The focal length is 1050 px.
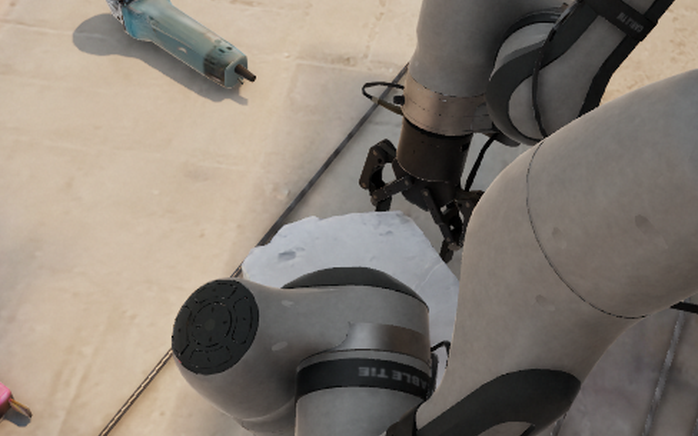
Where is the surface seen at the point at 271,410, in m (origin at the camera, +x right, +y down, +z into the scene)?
(-0.057, 0.141, 0.767)

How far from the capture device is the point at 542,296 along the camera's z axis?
540mm

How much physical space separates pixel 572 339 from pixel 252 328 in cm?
23.7

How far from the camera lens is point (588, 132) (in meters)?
0.512

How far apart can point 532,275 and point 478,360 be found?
6.6cm

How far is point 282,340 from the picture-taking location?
28.04 inches

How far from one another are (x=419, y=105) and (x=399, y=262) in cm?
18.1

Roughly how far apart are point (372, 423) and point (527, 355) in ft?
0.549

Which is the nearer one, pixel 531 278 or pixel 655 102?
pixel 655 102

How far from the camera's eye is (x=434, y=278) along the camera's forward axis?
1117 millimetres

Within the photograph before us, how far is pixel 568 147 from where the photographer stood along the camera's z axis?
0.520 metres

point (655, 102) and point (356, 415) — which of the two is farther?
point (356, 415)

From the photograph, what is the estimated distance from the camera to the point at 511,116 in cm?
93.6

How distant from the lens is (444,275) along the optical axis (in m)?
1.120

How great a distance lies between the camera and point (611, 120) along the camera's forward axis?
0.502 metres

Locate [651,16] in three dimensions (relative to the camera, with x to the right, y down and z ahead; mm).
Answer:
(255, -170, 880)

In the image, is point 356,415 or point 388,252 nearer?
point 356,415
